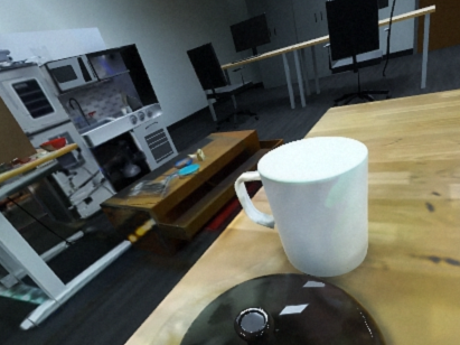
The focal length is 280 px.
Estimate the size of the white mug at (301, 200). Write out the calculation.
Physical span ≈ 10.0 cm
Opposite edges: (301, 140), (301, 272)
Apparent span = 272 - 140 = 132 px
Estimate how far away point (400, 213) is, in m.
0.241
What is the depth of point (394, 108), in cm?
48.3
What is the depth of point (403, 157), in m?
0.325
